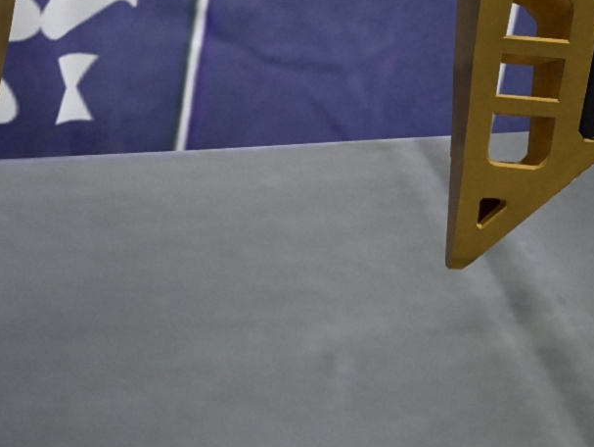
Pixel [452, 169] sits 0.354 metres from the camera.
Along the camera's viewing axis, pixel [583, 125] is 0.327 metres out.
Going straight from pixel [569, 169] to pixel [533, 200] covers 0.008 metres.
The range from the camera to pixel [476, 89] is 0.325 metres.
The camera is separated from pixel [533, 200] by 0.333 metres.
The distance from the camera to pixel [475, 148] is 0.329 metres.
